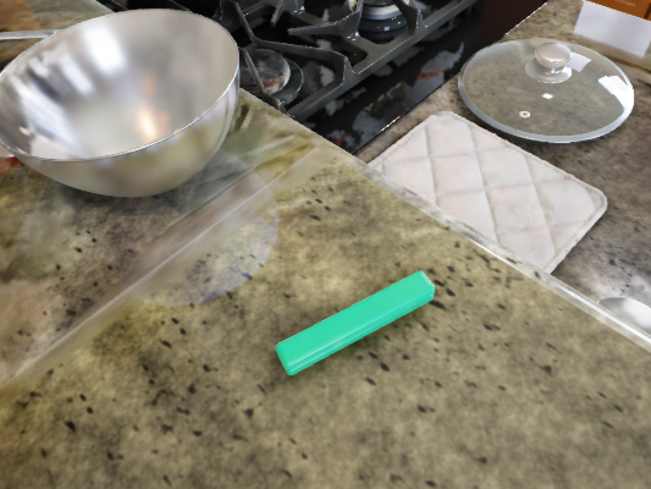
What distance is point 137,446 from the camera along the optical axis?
0.640ft

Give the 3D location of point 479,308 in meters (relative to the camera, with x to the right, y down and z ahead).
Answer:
(0.070, 0.029, 0.217)

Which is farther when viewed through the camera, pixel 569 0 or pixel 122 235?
pixel 569 0

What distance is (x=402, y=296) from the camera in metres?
0.210

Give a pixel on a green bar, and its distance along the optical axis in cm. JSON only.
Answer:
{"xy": [367, 316], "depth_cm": 20.6}

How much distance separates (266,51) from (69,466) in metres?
0.523

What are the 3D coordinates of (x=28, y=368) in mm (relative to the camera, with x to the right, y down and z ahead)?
(-132, 55, 220)

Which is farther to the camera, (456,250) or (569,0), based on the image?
(569,0)

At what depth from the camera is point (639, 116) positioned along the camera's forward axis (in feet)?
1.708

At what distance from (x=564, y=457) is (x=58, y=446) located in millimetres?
198

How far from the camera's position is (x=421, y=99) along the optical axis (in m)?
0.564

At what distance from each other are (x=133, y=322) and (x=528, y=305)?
0.182 m

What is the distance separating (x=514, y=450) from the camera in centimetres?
18.1

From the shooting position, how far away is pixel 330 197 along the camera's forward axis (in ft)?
0.866

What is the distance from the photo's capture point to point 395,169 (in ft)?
1.619

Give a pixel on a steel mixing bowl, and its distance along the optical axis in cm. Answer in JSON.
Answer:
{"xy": [156, 106], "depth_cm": 30.0}

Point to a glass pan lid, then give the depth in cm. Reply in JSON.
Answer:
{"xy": [555, 105], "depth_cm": 50.5}

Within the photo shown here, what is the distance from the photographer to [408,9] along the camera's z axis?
1.932ft

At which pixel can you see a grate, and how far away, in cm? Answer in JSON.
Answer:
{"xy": [418, 29], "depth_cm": 59.5}

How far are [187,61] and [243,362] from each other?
0.183 metres

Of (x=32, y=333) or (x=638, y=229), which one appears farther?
(x=638, y=229)
